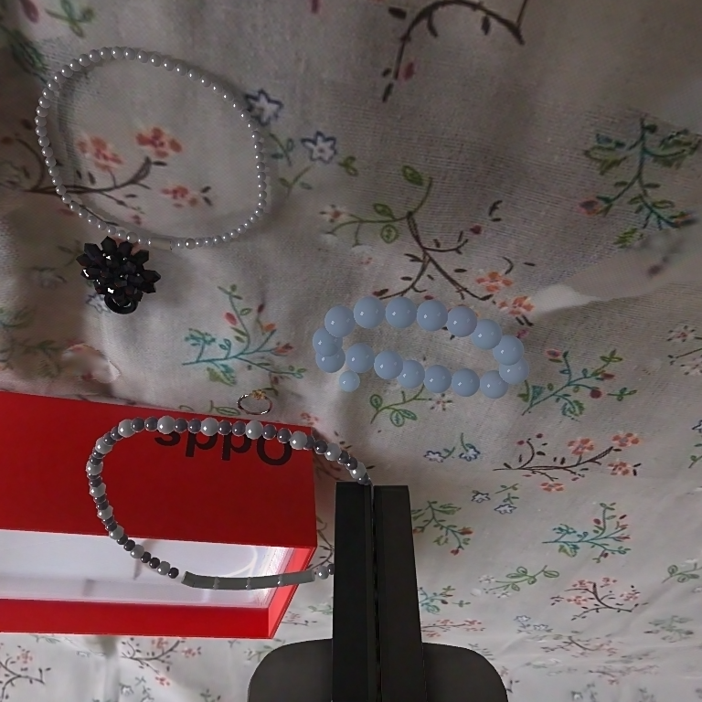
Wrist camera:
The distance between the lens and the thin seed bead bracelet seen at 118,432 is 0.101 m.
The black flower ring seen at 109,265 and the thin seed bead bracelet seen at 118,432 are 0.101 m apart.
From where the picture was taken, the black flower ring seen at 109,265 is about 0.186 m away.
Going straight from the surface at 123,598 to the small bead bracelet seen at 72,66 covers 0.229 m.
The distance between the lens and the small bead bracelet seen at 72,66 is 0.144 m.
